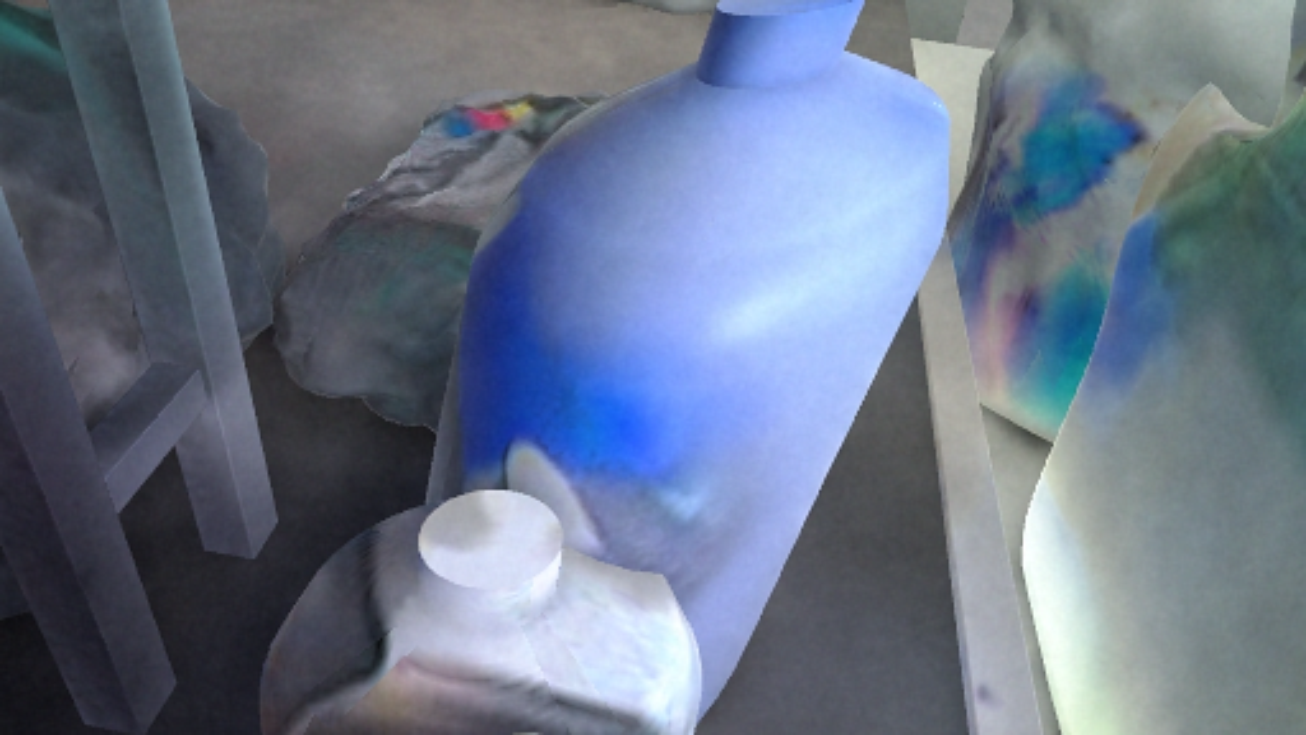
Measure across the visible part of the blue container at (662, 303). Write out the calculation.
Actual span ≈ 21.4 cm
Opposite edges: (487, 219), (862, 400)
Span in the image = √((862 - 487)² + (400 - 219)²) = 416 px
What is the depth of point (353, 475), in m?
0.80
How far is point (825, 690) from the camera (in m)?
0.68
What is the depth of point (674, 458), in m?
0.42
